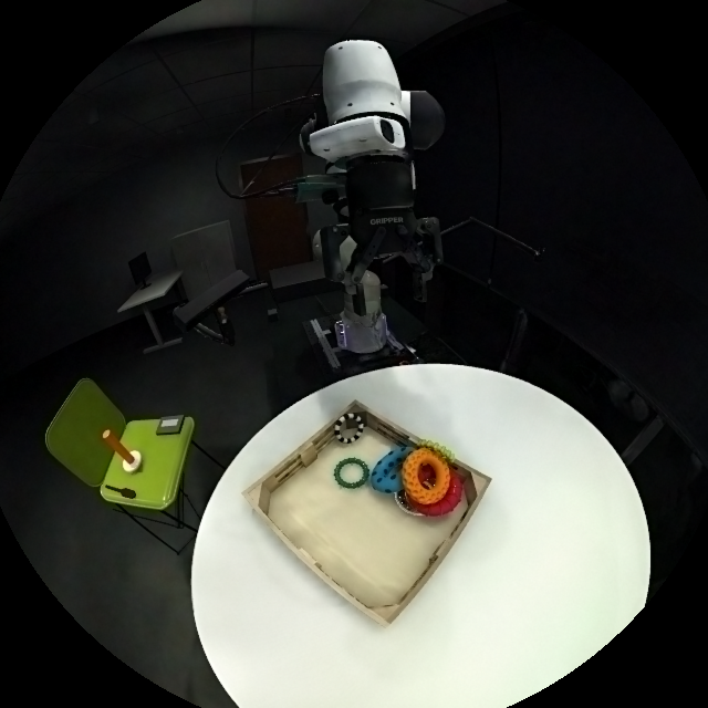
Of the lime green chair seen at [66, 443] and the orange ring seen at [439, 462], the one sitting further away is the lime green chair.
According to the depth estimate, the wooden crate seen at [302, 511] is 0.389 m from the camera.
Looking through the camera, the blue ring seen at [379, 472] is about 0.412 m away.
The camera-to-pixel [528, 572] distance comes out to 0.255 m.
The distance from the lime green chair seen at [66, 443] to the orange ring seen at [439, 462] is 1.257 m.
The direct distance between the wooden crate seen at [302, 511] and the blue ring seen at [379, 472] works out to 0.149 m.
